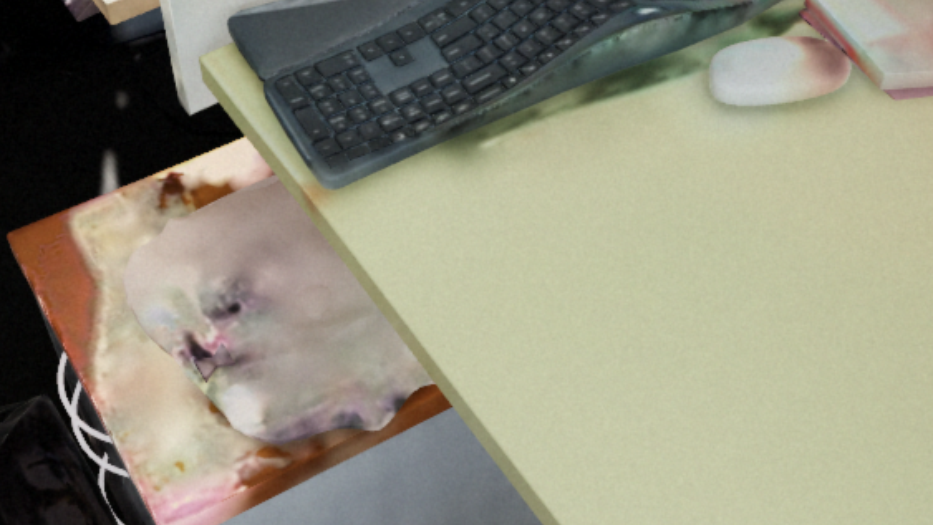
The white mouse @ x=761, y=83 — real length in centimeters? Tell me briefly.
Probably 11.2 cm.
Let me know the depth of the white mouse @ x=761, y=83. In centimeters, please. Tell me briefly.
Approximately 107.4 cm.
Please give distance of the keyboard @ x=377, y=93 from the white mouse @ x=761, y=83. In centimeters, please. Tell me briefly.
Close to 29.6 cm.
